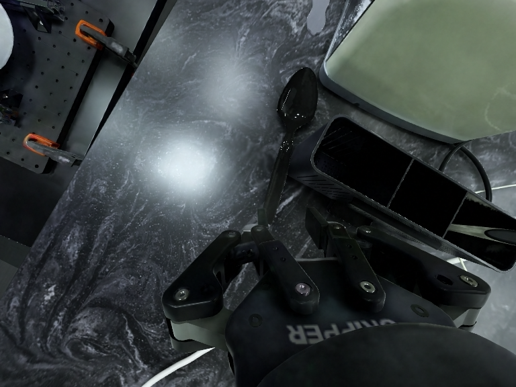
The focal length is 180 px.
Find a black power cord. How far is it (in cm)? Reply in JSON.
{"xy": [485, 177], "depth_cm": 29.5}
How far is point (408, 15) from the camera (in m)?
0.147
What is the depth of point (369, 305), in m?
0.064
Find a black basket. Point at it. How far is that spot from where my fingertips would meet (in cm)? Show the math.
Where the fingertips would meet: at (285, 216), depth ≈ 17.0 cm
Black basket: at (348, 160), depth ≈ 25.7 cm
Ahead = object depth - fingertip depth = 25.7 - 17.0 = 8.7 cm
Right of the fingertips ≈ 10.5 cm
Down from the fingertips ≈ -6.9 cm
Total distance = sqrt(ahead^2 + right^2 + down^2) = sqrt(8.7^2 + 10.5^2 + (-6.9)^2) = 15.3 cm
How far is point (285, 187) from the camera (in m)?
0.283
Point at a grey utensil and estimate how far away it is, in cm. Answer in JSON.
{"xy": [318, 6], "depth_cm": 25.5}
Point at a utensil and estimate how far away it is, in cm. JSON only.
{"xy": [502, 233], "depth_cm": 20.0}
